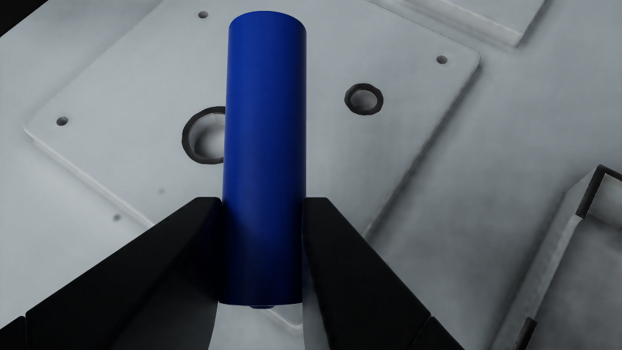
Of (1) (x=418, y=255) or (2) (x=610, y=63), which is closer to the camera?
(1) (x=418, y=255)

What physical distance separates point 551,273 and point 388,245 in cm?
4.3

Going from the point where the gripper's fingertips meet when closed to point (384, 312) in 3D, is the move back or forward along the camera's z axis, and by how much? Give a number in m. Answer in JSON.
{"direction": "back", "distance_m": 0.035}

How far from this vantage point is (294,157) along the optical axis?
7.5 centimetres

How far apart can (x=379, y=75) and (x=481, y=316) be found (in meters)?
0.08

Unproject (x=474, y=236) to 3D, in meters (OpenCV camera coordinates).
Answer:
(0.049, 0.018, 0.133)

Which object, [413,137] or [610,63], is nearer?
[413,137]

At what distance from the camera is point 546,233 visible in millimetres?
130

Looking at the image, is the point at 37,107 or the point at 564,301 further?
the point at 37,107

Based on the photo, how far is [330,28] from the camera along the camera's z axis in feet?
0.53

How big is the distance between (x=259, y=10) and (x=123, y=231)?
9.2 cm

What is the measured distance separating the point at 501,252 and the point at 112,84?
0.445 feet

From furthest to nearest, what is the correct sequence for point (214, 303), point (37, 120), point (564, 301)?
point (37, 120)
point (564, 301)
point (214, 303)

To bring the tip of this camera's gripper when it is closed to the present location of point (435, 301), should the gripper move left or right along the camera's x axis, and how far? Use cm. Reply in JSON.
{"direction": "right", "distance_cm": 4.4}

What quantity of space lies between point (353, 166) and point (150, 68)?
79mm

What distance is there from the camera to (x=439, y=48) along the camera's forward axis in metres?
0.15

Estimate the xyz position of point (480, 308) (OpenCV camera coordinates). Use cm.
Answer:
(4.7, 3.7, 12.3)

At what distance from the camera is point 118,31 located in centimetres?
17.3

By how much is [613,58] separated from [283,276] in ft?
0.52

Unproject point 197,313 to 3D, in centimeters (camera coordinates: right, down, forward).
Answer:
(-1.6, 1.9, 6.2)

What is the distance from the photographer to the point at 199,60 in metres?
0.15

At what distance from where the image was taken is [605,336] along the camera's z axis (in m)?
0.12

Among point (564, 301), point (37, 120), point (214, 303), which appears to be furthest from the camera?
point (37, 120)

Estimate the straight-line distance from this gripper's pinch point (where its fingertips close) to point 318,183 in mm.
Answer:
56

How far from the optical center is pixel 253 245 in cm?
7.0

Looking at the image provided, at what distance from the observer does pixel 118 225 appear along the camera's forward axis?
5.39 inches

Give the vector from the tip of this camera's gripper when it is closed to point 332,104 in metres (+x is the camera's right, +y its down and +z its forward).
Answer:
(0.016, -0.031, 0.067)
